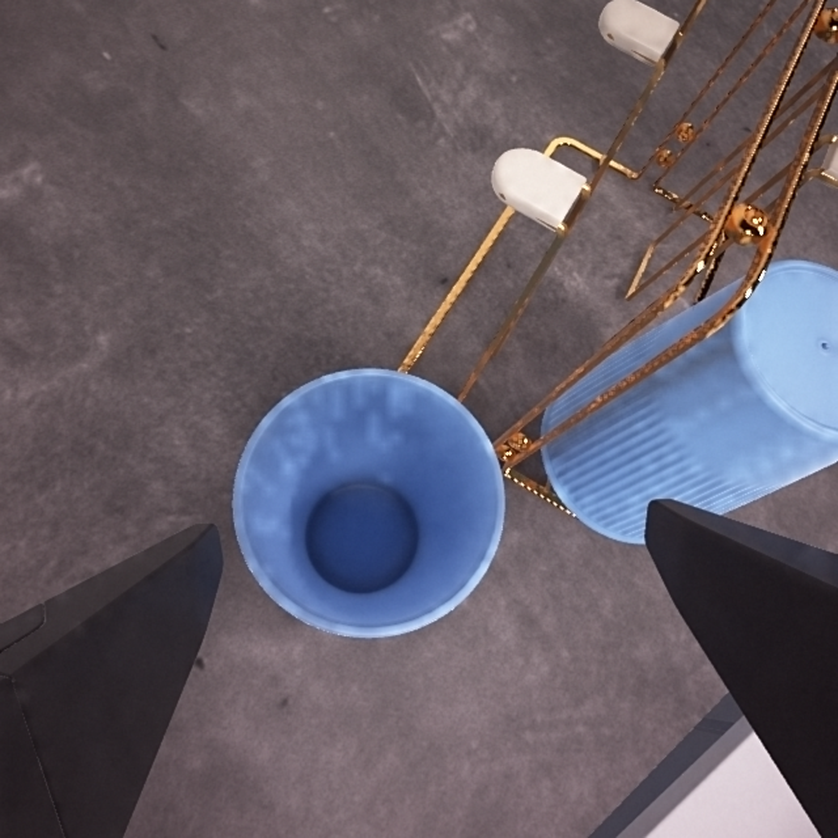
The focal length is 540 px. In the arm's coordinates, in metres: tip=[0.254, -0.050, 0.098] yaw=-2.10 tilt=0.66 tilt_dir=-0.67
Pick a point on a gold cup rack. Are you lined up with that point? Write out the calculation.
Gold cup rack: pixel (652, 30)
Spot straight below the gripper: (383, 578)
Error right in the image ≈ 0.093 m
Error up in the image ≈ 0.176 m
Image right, in the arm's axes = (cos(yaw), sin(yaw)) = (cos(-2.10), sin(-2.10)) = (-0.505, -0.863)
Image up, in the arm's axes = (-sin(yaw), cos(yaw)) = (0.863, -0.505)
Move = error right * image right + error up * image up = 0.093 * (-0.505, -0.863) + 0.176 * (0.863, -0.505) = (0.105, -0.169) m
Goal = tip + move = (0.254, -0.050) + (0.105, -0.169) = (0.359, -0.219) m
Length of the move = sqrt(0.105^2 + (-0.169)^2) = 0.199 m
Lined up (within 0.02 m)? 0.199 >= 0.02, so no
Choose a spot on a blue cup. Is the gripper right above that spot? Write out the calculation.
Blue cup: pixel (397, 510)
Spot straight below the gripper: (383, 578)
Error right in the image ≈ 0.008 m
Error up in the image ≈ 0.032 m
Image right, in the arm's axes = (cos(yaw), sin(yaw)) = (cos(-2.10), sin(-2.10)) = (-0.505, -0.863)
Image up, in the arm's axes = (-sin(yaw), cos(yaw)) = (0.863, -0.505)
Move = error right * image right + error up * image up = 0.008 * (-0.505, -0.863) + 0.032 * (0.863, -0.505) = (0.024, -0.023) m
Goal = tip + move = (0.254, -0.050) + (0.024, -0.023) = (0.278, -0.073) m
Length of the move = sqrt(0.024^2 + (-0.023)^2) = 0.033 m
Lined up (within 0.02 m)? 0.033 >= 0.02, so no
